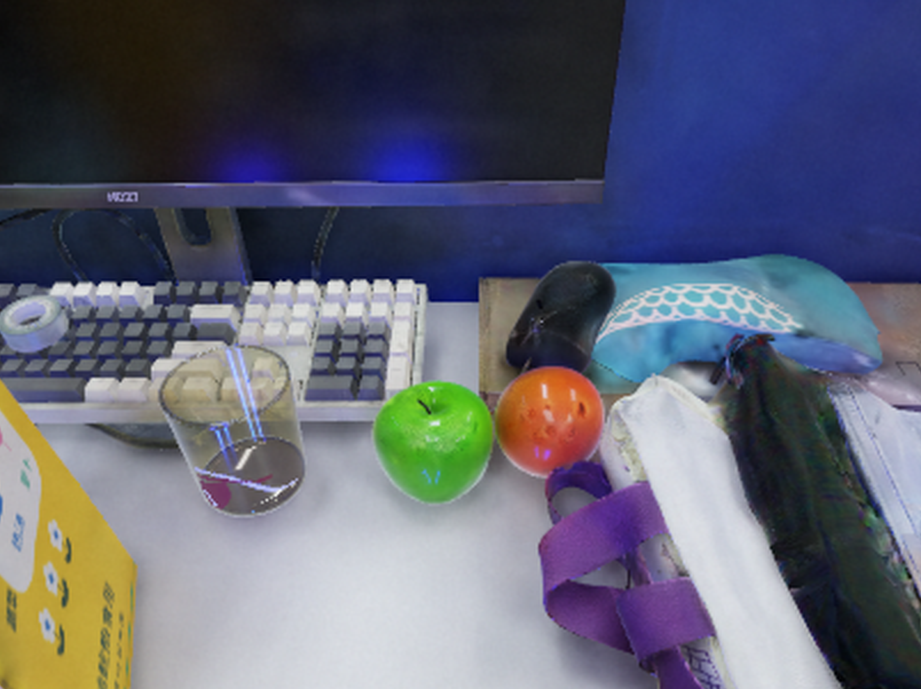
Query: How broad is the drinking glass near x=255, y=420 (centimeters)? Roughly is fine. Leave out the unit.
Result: 7
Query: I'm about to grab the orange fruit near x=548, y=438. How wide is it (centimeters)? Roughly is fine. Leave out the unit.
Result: 7
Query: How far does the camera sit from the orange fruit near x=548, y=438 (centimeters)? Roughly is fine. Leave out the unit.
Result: 45
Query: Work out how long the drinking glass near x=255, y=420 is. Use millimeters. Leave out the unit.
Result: 115
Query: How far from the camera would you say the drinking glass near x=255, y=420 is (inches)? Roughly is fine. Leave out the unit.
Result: 17
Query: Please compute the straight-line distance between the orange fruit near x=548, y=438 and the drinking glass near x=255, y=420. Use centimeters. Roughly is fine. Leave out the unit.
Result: 18
